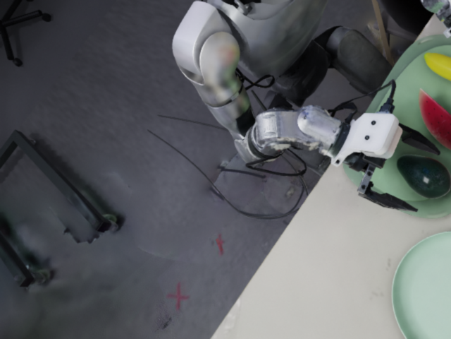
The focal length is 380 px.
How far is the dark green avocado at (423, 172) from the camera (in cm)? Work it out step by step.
Physical size ≈ 8.6 cm
Edges: (405, 154), (445, 194)
Apparent size = √((445 - 405)² + (194 - 154)²) = 57 px
Depth = focal length × physical size / apparent size = 380 × 8.6 / 57 = 57.3 cm
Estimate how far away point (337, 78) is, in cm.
162.4
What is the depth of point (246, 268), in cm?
149.2
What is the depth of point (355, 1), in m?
1.72
